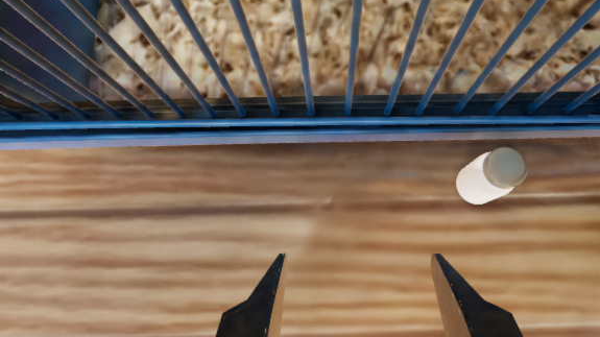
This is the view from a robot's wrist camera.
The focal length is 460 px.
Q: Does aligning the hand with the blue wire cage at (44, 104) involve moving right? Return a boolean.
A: false
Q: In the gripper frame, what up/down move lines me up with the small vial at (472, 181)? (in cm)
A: down: 1.9
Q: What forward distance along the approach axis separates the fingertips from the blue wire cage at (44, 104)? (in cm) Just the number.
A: 5.5
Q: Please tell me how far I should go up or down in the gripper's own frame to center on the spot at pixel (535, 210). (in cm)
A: down: 4.7
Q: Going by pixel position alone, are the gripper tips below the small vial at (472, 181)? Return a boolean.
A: true
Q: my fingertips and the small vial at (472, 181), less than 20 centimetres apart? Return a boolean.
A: true
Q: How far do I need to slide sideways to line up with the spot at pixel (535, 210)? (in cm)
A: right: 10.8
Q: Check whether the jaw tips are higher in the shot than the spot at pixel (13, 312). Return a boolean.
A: true
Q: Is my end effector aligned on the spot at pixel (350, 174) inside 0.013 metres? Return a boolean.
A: false
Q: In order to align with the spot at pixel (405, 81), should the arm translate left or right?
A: right
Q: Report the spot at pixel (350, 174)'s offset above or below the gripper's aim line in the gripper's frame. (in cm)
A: down: 3.1
